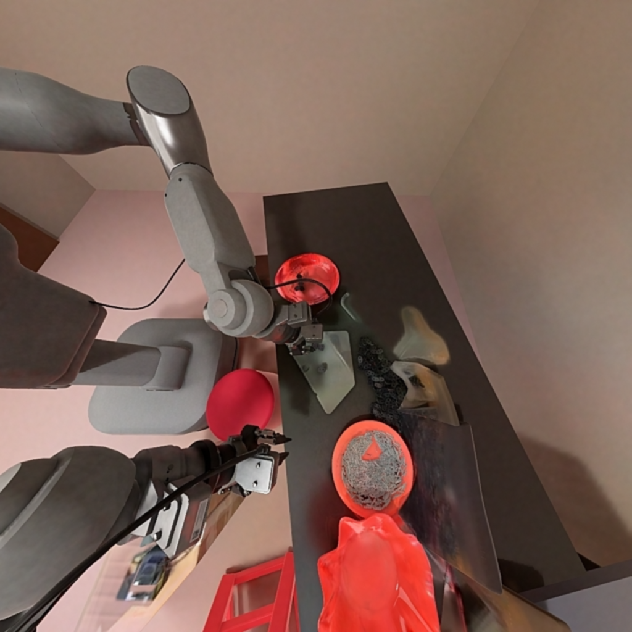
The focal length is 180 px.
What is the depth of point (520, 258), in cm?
96.4
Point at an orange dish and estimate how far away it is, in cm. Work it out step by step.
Pixel: (363, 426)
Edge pixels: (332, 469), (412, 469)
Size in the image = 412 − 332 = 80 px
Physical size ≈ 19.7 cm
Distance = focal length × physical size ÷ size in the image = 180 × 19.7 ÷ 80 = 44.3 cm
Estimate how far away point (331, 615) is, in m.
0.35
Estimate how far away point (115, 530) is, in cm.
16.0
